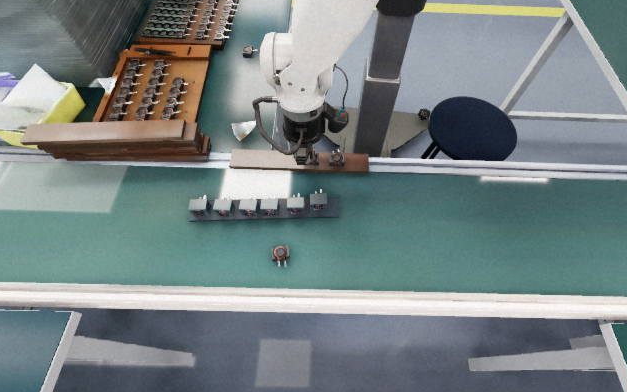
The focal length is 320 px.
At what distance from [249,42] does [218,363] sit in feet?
3.62

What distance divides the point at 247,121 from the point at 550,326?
1.38 m

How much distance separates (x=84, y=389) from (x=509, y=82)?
2.52 m

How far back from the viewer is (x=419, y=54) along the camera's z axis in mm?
2012

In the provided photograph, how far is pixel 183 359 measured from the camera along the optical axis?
1151mm

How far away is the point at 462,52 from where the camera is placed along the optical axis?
2.02 metres

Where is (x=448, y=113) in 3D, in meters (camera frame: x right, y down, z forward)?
(0.493, -0.301, 1.131)

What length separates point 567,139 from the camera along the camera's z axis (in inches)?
65.78

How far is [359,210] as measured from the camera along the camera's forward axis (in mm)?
664

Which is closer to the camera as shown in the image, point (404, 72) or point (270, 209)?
point (270, 209)

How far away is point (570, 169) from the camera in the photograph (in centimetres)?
70.2

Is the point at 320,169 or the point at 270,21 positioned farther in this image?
the point at 270,21

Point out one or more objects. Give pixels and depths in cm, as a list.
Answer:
- yellow box [73,108]: 78.1 cm
- dark strip [332,205]: 66.3 cm
- brown strip [273,157]: 71.7 cm
- aluminium conveyor rail [525,167]: 70.7 cm
- brown board [108,131]: 66.3 cm
- orange tray [192,56]: 86.3 cm

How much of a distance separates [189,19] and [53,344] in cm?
85.0

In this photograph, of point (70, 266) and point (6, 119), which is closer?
point (70, 266)

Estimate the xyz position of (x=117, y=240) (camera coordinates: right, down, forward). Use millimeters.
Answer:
(-374, 84, 644)

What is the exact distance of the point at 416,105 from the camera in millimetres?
1802

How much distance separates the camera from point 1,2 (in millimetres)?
647
